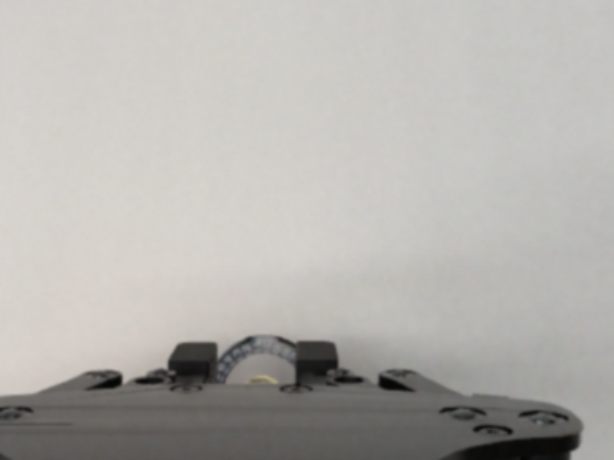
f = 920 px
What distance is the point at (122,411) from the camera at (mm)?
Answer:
121 mm.
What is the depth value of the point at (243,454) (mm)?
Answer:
103 mm.
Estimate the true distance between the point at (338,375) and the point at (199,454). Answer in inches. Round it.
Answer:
2 in.
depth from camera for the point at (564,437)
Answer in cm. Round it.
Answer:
11 cm.
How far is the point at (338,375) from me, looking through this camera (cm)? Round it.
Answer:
16 cm.
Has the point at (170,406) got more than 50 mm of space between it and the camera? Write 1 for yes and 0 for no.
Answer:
1
